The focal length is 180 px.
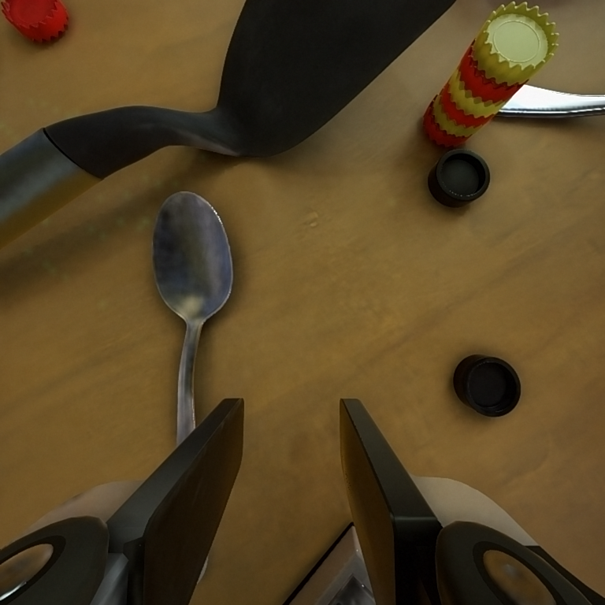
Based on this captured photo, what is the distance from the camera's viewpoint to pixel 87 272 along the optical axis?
0.329ft

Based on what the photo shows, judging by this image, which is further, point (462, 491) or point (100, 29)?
point (100, 29)

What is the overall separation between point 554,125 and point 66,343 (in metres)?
0.322

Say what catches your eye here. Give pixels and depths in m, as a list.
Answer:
- silver spoon (199,276): 0.098 m
- black disc (462,180): 0.103 m
- black spatula (284,84): 0.091 m
- yellow chip (482,109): 0.089 m

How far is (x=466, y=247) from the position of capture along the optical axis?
0.105 metres

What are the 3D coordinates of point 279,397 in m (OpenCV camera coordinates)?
(-0.013, 0.052, 0.097)

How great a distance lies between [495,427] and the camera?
97 millimetres

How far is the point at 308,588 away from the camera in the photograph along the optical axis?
85 mm

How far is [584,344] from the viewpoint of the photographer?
4.00 inches

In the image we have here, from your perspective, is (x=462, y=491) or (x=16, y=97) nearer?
(x=462, y=491)

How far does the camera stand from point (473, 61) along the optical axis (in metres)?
0.084

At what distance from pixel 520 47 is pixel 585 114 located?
0.083 meters

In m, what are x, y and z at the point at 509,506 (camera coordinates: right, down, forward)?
(0.111, 0.109, 0.094)

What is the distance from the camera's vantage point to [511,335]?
0.332 ft

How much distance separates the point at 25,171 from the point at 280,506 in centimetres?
19.3

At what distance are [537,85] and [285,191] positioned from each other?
7.06 inches

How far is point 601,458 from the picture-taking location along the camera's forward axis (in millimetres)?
97
